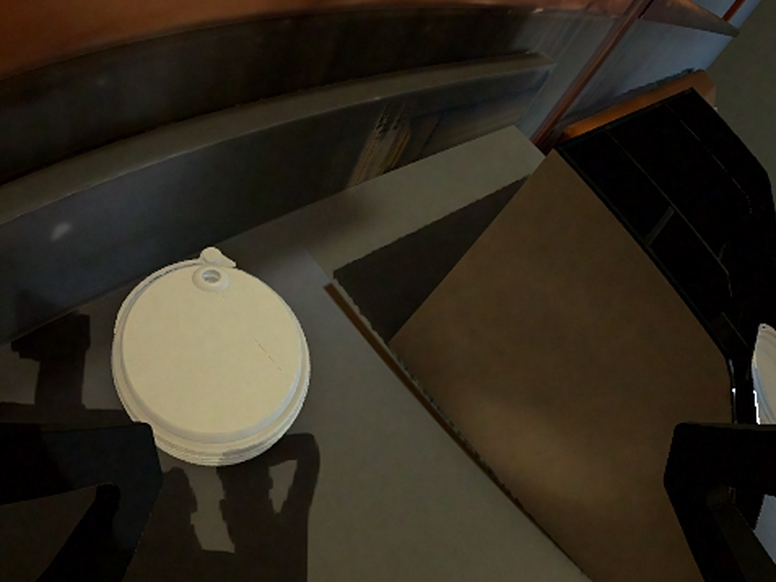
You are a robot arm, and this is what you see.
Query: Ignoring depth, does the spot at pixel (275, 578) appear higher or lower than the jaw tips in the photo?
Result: lower
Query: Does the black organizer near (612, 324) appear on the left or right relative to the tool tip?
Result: right
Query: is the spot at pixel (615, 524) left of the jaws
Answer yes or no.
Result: no
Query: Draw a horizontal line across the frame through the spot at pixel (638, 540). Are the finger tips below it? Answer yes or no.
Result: no
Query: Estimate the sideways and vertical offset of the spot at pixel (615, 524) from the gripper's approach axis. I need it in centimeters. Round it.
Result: right: 10 cm, down: 10 cm
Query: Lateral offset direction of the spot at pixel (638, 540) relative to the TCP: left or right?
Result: right
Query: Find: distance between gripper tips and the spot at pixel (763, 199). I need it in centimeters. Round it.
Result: approx. 35 cm
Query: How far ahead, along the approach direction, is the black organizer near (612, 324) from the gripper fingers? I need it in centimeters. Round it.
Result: approx. 7 cm
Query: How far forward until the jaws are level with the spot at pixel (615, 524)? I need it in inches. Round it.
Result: approx. 4 in
